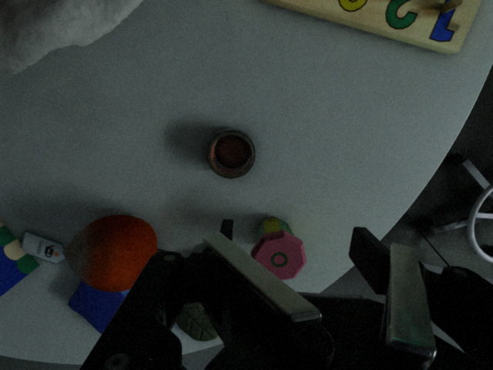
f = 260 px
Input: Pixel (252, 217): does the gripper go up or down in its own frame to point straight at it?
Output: down
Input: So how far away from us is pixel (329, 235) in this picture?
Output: 29.1 centimeters
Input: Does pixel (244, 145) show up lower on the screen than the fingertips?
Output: no
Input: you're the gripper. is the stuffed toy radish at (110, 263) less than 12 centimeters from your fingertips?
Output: no
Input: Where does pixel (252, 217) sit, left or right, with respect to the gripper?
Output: left
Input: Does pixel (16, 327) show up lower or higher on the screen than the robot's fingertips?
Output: lower
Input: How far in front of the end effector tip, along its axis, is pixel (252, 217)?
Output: 10.9 centimeters
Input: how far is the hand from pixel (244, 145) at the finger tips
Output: 12.1 centimeters
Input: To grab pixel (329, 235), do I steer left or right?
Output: right
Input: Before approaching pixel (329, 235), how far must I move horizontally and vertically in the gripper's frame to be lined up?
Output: 6.5 centimeters to the right, 6.0 centimeters down
